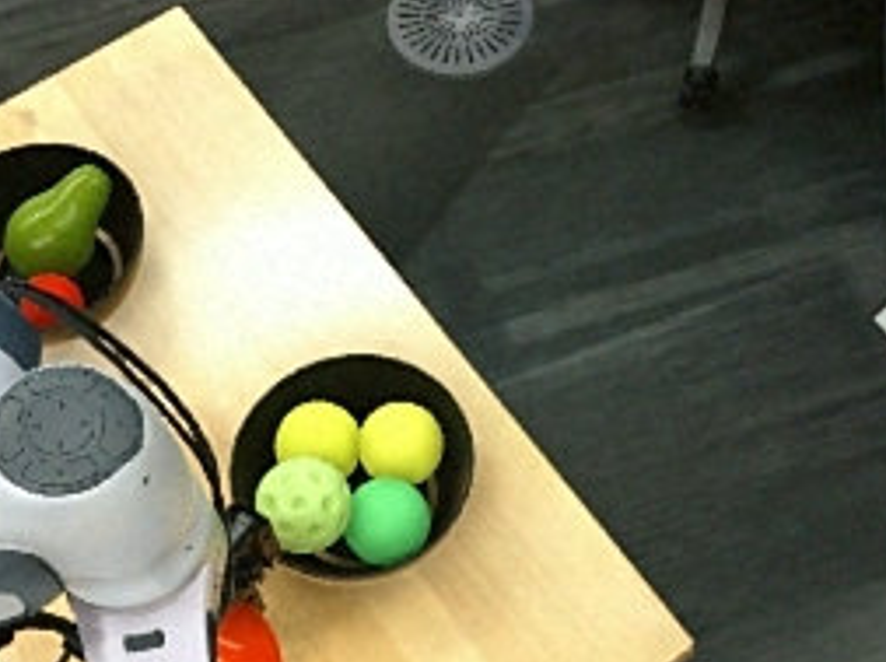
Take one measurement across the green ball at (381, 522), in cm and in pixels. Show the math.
Physical size ~ 6.1 cm
Edges: (347, 540), (427, 500)
Size in the image = sqrt((427 - 347)**2 + (540 - 500)**2) = 89 px
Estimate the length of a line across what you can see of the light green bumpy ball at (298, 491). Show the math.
Physical size ~ 6.4 cm
Edges: (280, 463), (331, 542)
Size in the image = sqrt((331 - 280)**2 + (542 - 463)**2) = 94 px
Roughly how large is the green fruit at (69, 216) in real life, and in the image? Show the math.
Physical size ~ 9.6 cm
Edges: (17, 269), (108, 178)
Size in the image = sqrt((108 - 17)**2 + (269 - 178)**2) = 129 px
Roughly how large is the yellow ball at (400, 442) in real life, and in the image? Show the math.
Physical size ~ 5.7 cm
Edges: (360, 434), (440, 450)
Size in the image = sqrt((440 - 360)**2 + (450 - 434)**2) = 82 px
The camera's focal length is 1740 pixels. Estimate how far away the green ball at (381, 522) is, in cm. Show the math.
Depth = focal length * physical size / size in the image = 1740 * 6.1 / 89 = 119.3 cm
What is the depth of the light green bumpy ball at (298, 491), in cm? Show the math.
Depth = focal length * physical size / size in the image = 1740 * 6.4 / 94 = 118.5 cm
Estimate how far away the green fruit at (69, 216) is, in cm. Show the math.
Depth = focal length * physical size / size in the image = 1740 * 9.6 / 129 = 129.5 cm
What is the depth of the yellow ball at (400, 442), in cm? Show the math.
Depth = focal length * physical size / size in the image = 1740 * 5.7 / 82 = 121.0 cm
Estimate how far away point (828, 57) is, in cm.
252.9
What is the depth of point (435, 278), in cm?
236.8
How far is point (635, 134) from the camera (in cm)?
247.4
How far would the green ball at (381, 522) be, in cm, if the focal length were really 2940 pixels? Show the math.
Depth = focal length * physical size / size in the image = 2940 * 6.1 / 89 = 201.5 cm
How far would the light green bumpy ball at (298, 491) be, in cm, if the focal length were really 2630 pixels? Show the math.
Depth = focal length * physical size / size in the image = 2630 * 6.4 / 94 = 179.1 cm
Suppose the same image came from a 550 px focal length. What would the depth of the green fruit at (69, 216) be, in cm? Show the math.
Depth = focal length * physical size / size in the image = 550 * 9.6 / 129 = 40.9 cm
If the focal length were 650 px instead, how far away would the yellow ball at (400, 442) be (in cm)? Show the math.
Depth = focal length * physical size / size in the image = 650 * 5.7 / 82 = 45.2 cm
